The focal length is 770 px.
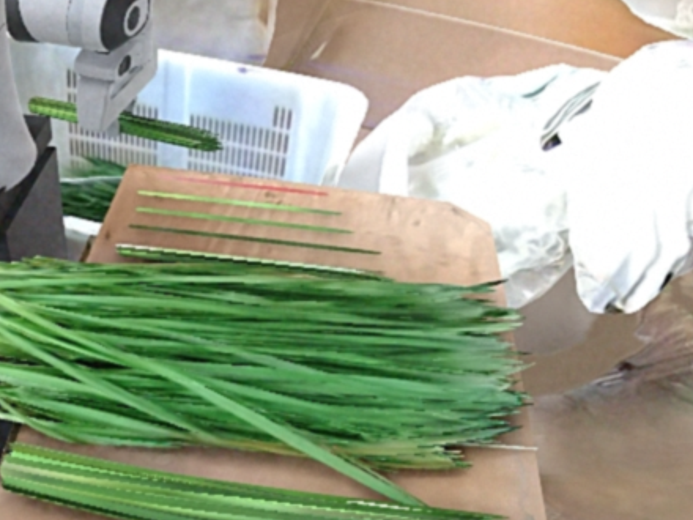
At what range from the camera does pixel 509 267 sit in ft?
3.644

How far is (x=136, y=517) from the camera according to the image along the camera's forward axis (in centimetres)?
43.0

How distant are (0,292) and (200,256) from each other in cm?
17.0

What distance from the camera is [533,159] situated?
3.850 ft

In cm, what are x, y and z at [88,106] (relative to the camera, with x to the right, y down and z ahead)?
(-33.8, -20.3, 96.8)

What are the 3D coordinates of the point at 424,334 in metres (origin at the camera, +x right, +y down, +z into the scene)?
(0.057, 0.054, 0.561)

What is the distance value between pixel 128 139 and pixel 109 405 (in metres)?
0.912

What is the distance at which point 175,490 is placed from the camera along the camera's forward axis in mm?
436

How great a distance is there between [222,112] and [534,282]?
0.572 metres

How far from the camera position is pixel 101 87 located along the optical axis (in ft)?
3.141

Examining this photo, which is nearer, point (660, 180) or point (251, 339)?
point (251, 339)

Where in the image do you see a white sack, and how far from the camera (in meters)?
(676, 172), 0.914 meters

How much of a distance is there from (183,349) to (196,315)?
0.039 m

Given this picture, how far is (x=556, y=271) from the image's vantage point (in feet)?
3.771

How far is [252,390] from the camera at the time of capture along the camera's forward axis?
0.496m

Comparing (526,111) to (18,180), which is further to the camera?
(526,111)

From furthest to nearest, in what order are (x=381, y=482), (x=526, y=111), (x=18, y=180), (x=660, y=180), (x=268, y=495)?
(x=526, y=111), (x=660, y=180), (x=18, y=180), (x=381, y=482), (x=268, y=495)

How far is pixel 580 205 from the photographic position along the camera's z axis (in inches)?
39.93
